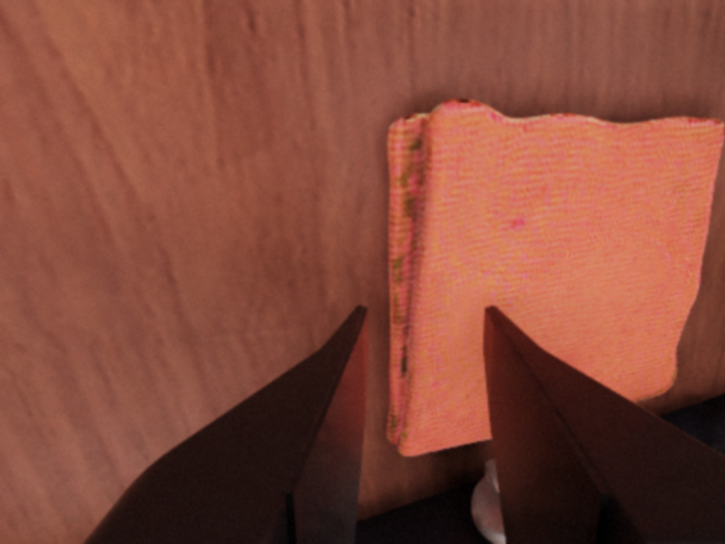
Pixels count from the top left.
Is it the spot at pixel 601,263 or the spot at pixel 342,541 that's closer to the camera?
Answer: The spot at pixel 342,541
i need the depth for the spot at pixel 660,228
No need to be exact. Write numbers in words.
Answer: Fifteen centimetres
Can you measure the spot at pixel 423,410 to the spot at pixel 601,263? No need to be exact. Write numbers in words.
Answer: Seven centimetres
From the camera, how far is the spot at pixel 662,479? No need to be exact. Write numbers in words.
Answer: Six centimetres
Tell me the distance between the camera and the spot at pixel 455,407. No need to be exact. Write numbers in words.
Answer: Sixteen centimetres
